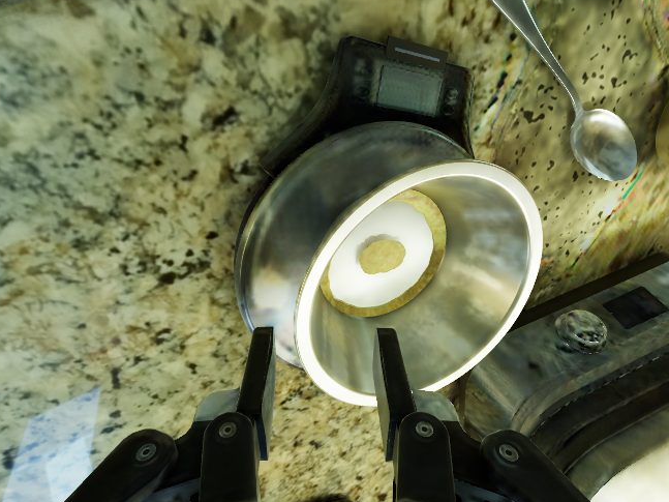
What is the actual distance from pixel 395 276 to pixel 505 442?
153 millimetres

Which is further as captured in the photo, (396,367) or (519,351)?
(519,351)

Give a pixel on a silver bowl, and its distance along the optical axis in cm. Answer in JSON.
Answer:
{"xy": [441, 301], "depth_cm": 25.1}

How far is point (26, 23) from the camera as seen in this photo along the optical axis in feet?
0.501

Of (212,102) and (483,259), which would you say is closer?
(212,102)

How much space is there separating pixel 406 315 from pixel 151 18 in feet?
0.689

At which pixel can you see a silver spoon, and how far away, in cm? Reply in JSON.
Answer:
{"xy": [590, 141], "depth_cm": 30.1}

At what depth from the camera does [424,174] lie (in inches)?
6.33

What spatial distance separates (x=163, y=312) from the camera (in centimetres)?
23.4

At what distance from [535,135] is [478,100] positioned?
6.2cm

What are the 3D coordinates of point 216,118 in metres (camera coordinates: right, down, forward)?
(-0.060, -0.068, 0.197)

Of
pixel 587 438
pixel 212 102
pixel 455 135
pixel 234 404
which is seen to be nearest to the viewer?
pixel 234 404

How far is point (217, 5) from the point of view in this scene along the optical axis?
0.574 ft

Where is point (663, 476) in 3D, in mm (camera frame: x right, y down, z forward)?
(228, 156, 286)

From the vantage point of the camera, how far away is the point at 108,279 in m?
0.213

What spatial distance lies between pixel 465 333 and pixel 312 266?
125mm

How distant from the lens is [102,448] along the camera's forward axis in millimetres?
263

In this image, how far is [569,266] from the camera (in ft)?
1.221

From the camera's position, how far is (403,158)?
212 mm
